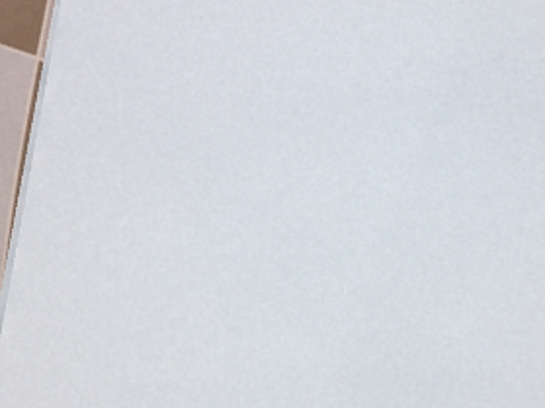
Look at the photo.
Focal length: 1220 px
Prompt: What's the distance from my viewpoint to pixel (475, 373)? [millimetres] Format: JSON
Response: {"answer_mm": 79}

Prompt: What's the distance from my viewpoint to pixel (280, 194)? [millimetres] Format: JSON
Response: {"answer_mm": 90}

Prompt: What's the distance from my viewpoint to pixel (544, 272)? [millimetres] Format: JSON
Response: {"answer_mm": 84}

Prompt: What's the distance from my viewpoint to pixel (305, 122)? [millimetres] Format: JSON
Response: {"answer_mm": 94}

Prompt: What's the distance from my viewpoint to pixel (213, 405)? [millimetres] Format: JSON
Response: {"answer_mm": 79}

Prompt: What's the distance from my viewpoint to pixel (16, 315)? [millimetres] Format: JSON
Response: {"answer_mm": 84}

